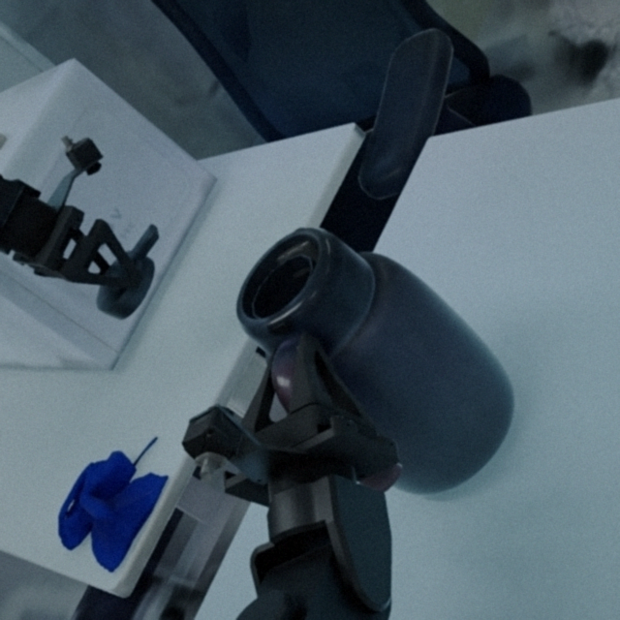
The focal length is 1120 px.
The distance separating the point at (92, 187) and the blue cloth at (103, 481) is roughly 0.4 m.
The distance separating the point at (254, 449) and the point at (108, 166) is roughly 0.8 m.
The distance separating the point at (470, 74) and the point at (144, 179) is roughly 0.5 m.
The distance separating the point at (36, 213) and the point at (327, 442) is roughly 0.5 m.
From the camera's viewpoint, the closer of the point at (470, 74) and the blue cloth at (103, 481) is the blue cloth at (103, 481).
